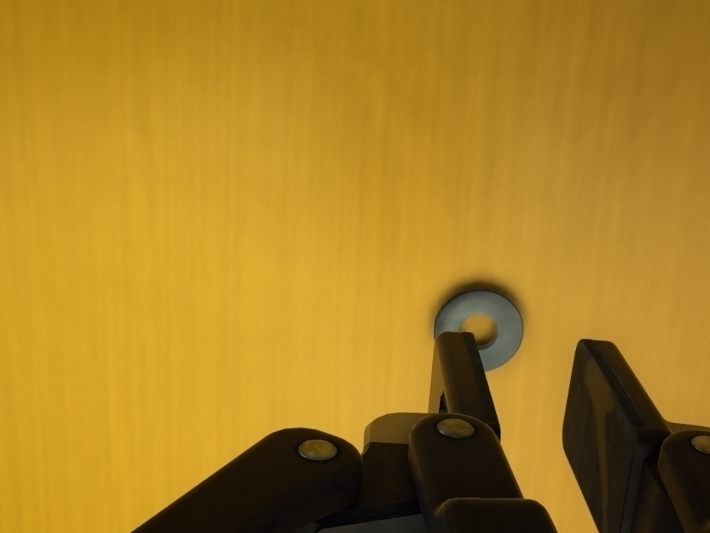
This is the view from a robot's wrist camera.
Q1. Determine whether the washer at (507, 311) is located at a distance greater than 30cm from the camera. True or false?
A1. False.

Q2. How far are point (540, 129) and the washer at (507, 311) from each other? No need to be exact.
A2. Approximately 4cm.

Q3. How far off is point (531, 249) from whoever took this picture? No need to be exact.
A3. Approximately 21cm.

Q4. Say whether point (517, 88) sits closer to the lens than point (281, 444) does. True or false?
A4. False.

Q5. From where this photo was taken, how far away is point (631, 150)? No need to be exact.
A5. Approximately 20cm.

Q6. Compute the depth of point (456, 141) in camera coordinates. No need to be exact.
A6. Approximately 20cm.

